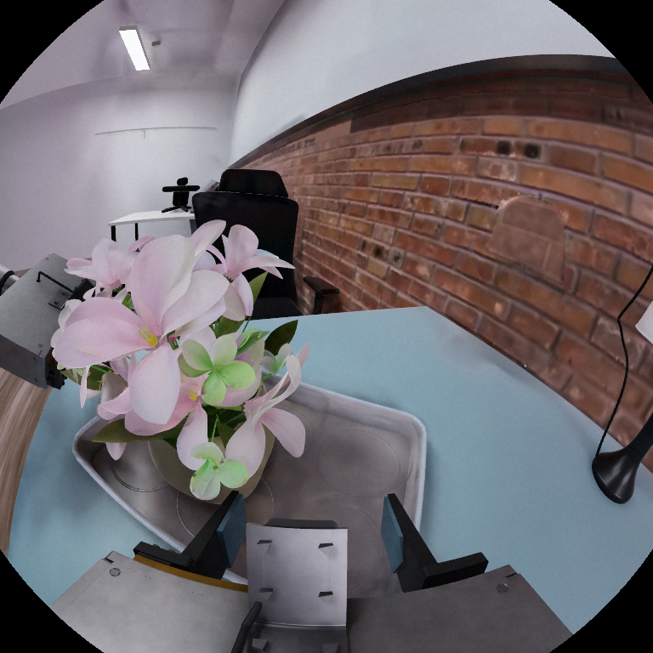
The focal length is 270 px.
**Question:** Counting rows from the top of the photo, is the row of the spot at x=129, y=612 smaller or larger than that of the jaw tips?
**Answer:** The row number is larger for the spot at x=129, y=612.

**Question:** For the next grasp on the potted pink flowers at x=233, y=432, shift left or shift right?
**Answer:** I'm going with left.

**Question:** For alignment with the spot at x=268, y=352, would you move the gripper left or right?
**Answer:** Left, that's it.

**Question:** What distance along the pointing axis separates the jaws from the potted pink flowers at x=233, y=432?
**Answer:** Roughly 0.7cm.

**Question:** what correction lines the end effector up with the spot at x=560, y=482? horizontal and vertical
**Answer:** 30.0cm to the right and 7.9cm down.

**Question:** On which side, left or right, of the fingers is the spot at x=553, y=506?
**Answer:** For the spot at x=553, y=506, it's right.

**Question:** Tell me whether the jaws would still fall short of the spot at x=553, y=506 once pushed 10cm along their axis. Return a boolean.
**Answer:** false

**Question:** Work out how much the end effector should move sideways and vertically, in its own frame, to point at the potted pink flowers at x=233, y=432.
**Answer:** Move 4.6cm to the left and 5.1cm up.

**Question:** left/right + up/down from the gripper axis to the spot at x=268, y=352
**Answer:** The gripper should go 2.8cm to the left and 9.7cm up.

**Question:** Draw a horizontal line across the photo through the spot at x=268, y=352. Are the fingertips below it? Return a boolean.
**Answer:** True.

